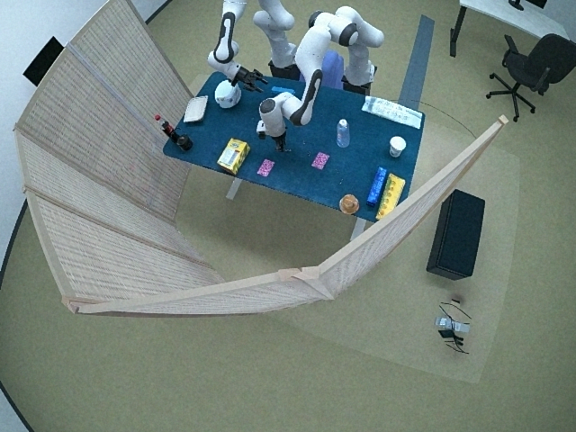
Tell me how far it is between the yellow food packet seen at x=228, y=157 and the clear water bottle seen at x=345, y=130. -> About 2.0 feet.
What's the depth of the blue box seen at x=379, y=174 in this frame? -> About 4.1 feet.
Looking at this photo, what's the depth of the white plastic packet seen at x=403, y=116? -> About 4.5 feet.
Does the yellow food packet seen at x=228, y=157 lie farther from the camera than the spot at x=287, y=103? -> Yes.
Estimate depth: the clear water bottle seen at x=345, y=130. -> About 4.1 feet.
